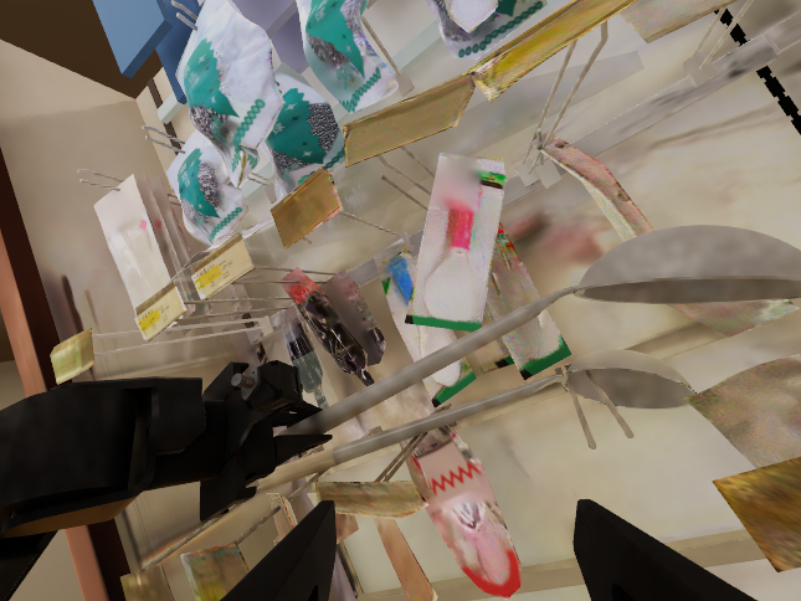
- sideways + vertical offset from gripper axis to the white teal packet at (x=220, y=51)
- left 20.1 centimetres / up 24.5 centimetres
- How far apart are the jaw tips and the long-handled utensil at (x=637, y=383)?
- 41.5 centimetres
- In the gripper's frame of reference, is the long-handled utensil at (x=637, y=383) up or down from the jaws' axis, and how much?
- down 11.0 centimetres
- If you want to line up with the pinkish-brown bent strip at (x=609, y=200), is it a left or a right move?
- right
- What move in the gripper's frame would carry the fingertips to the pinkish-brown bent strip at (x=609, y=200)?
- right 21.7 centimetres / up 10.5 centimetres / forward 32.4 centimetres
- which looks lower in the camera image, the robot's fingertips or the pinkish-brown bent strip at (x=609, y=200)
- the robot's fingertips
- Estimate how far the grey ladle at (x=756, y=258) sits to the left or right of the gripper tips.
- right 15.5 centimetres
